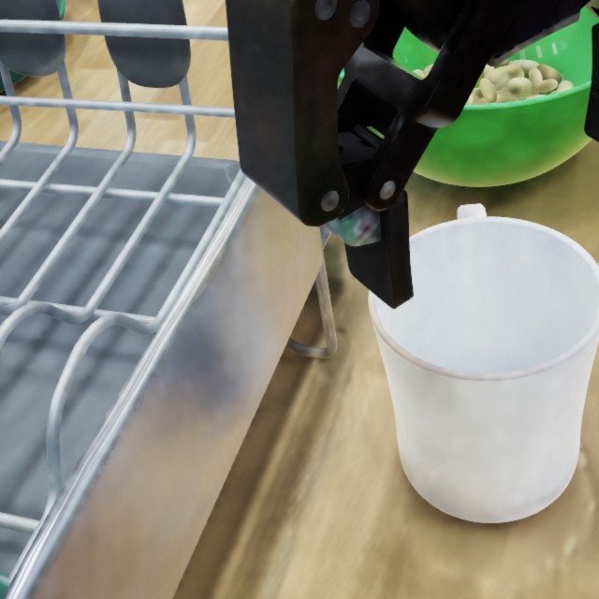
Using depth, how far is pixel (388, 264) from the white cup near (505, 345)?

12.2 centimetres

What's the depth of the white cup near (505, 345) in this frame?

36.5 centimetres

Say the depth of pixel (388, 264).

25.8 centimetres

